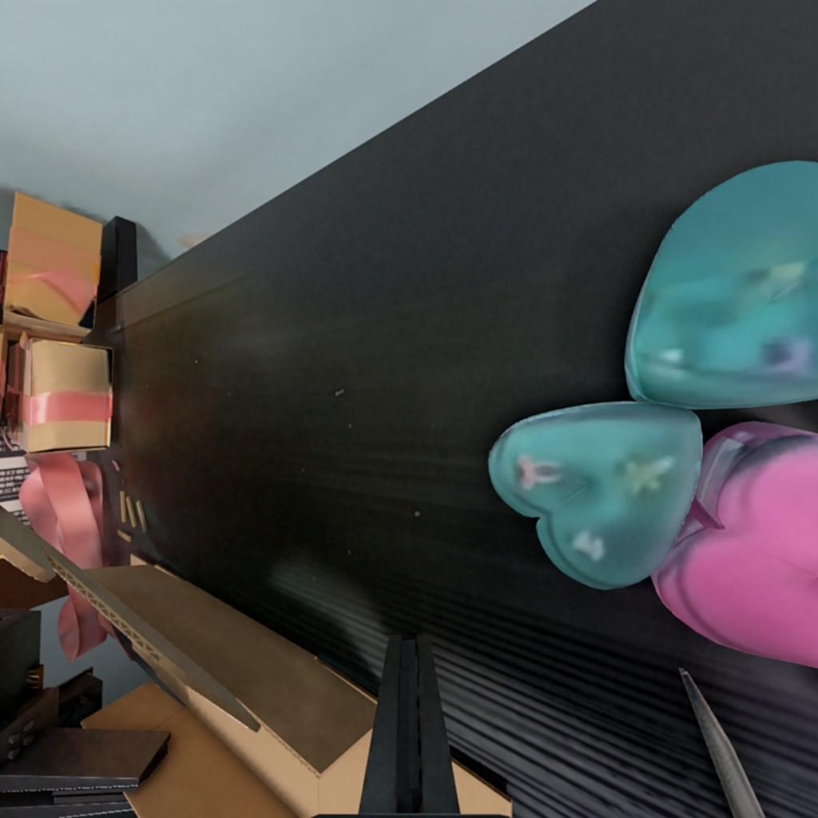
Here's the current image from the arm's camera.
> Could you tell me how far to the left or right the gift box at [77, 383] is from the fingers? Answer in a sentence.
My estimate is 266 mm left.
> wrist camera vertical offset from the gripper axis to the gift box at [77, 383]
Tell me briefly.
Just 101 mm up.
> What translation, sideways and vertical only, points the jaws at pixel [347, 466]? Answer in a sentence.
Slide 27 mm left and 59 mm up.
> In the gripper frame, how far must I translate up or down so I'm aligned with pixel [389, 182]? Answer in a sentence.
Shift 172 mm up.
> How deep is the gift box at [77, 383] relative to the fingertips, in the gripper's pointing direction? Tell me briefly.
155 mm from the fingertips.
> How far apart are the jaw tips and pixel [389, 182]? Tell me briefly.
Roughly 174 mm.
